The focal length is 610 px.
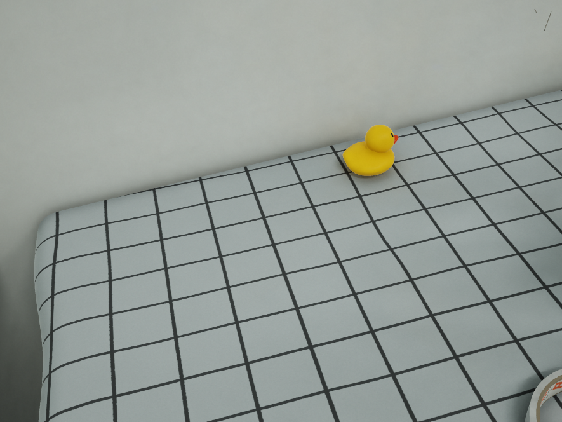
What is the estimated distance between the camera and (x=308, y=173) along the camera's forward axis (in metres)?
0.608

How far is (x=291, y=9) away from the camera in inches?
21.46

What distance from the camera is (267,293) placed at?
1.600ft

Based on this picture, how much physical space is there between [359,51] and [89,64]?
0.822 feet

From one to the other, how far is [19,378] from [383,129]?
1.662 feet

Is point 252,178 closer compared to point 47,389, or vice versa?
point 47,389

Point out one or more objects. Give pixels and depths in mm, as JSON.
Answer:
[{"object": "yellow rubber duck", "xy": [383, 138], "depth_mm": 579}]

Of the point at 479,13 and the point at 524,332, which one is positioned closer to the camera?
the point at 524,332

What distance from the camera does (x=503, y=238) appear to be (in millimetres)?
514

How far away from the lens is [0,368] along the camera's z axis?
699 mm

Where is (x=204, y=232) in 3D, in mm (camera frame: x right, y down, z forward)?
(-69, 20, 551)

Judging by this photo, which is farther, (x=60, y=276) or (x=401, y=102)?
(x=401, y=102)

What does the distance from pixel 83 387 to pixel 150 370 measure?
47mm

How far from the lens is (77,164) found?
57.4 centimetres

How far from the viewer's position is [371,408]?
40.1cm

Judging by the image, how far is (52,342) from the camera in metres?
0.471

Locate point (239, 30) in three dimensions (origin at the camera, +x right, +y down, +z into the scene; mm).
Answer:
(-37, -160, 543)

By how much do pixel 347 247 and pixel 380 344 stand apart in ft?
0.345
